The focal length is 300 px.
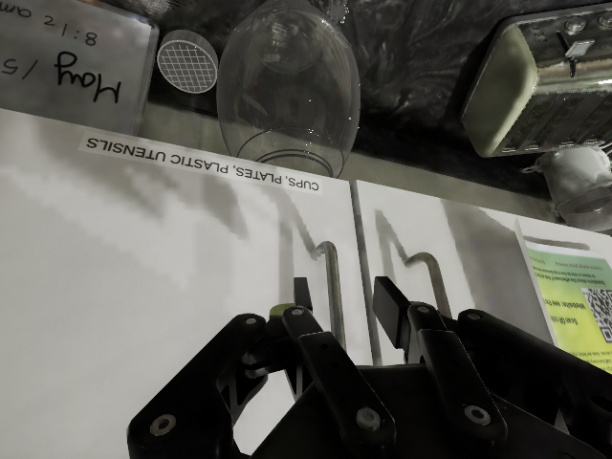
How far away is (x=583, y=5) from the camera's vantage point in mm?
576

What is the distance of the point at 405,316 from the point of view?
0.426 ft

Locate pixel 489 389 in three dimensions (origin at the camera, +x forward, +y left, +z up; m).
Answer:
(0.113, -0.069, -0.060)

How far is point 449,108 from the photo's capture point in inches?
30.86

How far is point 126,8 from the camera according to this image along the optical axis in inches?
21.15

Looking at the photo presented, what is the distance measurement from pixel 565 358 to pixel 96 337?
19.9 centimetres

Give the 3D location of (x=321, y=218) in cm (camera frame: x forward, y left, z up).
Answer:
(23.9, -1.2, 0.9)

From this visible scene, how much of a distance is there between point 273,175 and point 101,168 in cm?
11.7

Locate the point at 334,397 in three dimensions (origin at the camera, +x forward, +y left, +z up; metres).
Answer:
(0.072, -0.007, -0.041)

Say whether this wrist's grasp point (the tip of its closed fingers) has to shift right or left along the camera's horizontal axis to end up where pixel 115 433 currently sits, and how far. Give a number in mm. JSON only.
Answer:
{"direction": "left", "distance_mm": 109}

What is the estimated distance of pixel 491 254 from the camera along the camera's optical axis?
0.293 meters

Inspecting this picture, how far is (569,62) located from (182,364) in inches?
29.11

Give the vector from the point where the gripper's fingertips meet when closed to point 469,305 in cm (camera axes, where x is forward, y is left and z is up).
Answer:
(8.3, -11.8, -2.9)

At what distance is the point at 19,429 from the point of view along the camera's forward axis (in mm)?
126

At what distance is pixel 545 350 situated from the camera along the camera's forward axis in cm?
9.9

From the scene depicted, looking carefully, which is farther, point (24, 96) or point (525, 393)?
point (24, 96)

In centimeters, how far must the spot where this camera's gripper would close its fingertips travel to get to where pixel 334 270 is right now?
2.0

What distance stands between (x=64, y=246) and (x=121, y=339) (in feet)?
0.205

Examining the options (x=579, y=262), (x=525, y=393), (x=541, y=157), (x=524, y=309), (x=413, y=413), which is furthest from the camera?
(x=541, y=157)

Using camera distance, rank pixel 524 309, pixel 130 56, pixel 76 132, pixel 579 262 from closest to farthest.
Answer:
pixel 76 132
pixel 524 309
pixel 579 262
pixel 130 56

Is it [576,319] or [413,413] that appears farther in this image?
[576,319]

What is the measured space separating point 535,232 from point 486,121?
440 millimetres

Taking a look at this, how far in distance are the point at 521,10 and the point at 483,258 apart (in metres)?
0.589

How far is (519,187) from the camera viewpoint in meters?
0.974

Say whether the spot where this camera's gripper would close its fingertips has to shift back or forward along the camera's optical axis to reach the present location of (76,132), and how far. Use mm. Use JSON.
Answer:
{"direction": "forward", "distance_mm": 23}

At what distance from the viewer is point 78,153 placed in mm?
187

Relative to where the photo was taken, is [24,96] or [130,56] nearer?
[24,96]
